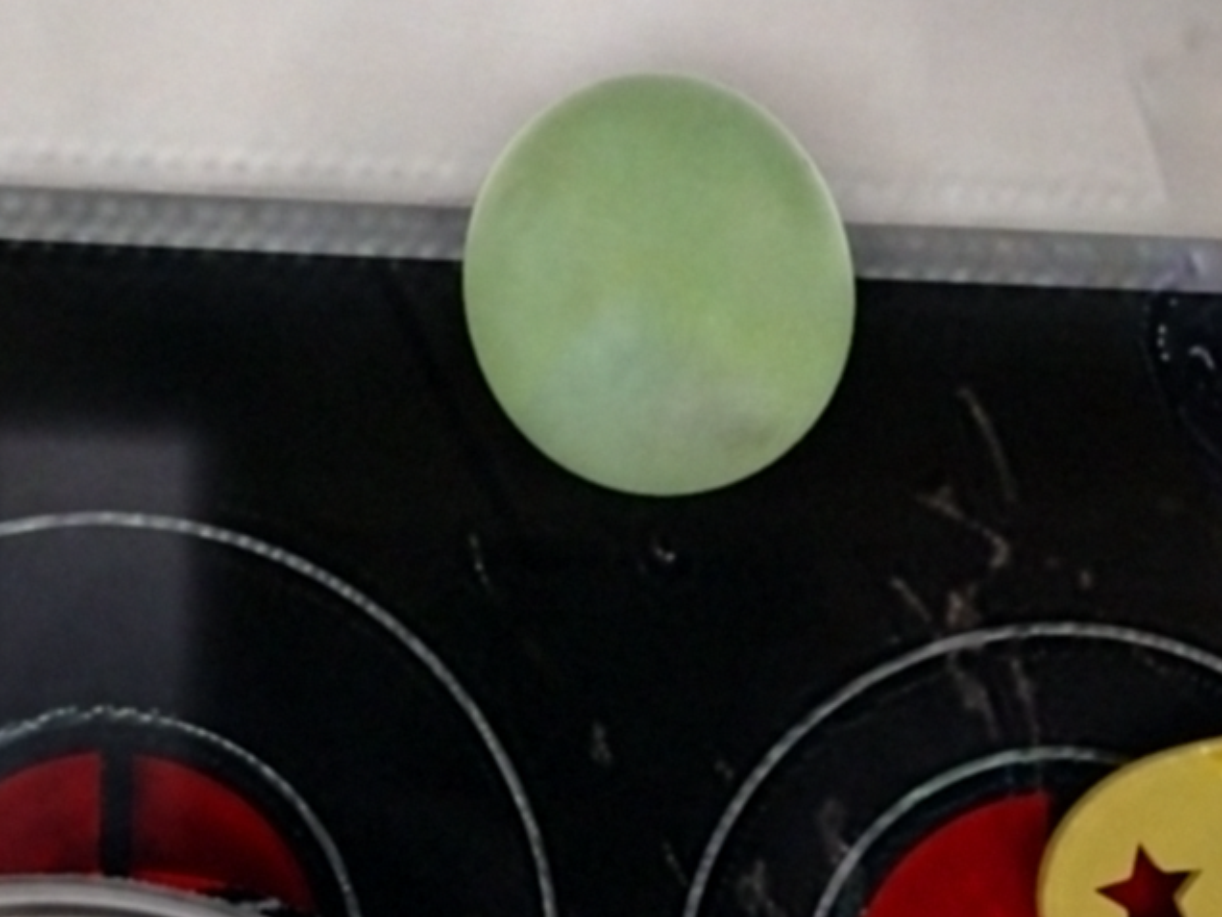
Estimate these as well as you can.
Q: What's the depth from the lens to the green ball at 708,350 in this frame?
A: Roughly 134 millimeters
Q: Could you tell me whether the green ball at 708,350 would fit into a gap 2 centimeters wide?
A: No
